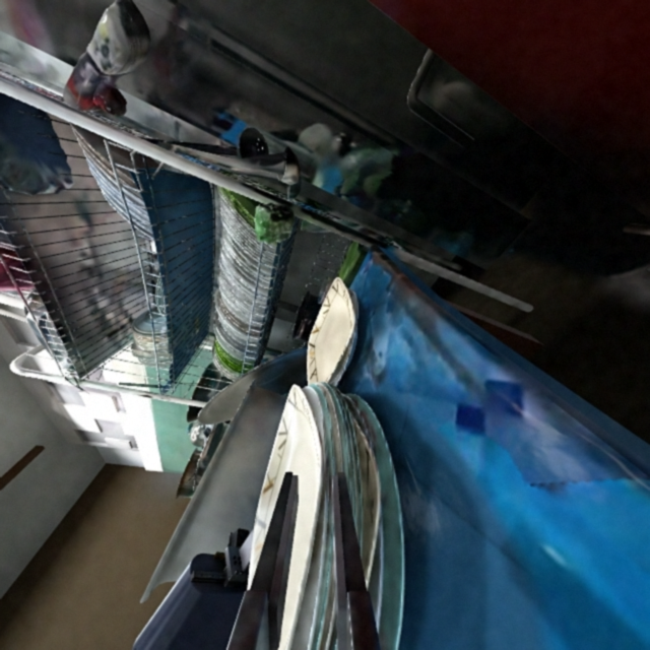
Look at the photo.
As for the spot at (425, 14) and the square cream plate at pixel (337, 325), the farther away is the square cream plate at pixel (337, 325).
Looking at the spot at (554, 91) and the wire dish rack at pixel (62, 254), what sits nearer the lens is the spot at (554, 91).
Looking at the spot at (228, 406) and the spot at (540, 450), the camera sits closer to the spot at (540, 450).
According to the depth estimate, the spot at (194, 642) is 224 millimeters from the camera.
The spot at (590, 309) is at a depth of 448 millimeters.
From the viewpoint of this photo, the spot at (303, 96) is 457 millimeters away.
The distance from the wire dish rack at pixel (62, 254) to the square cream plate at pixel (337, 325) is 745 millimeters.
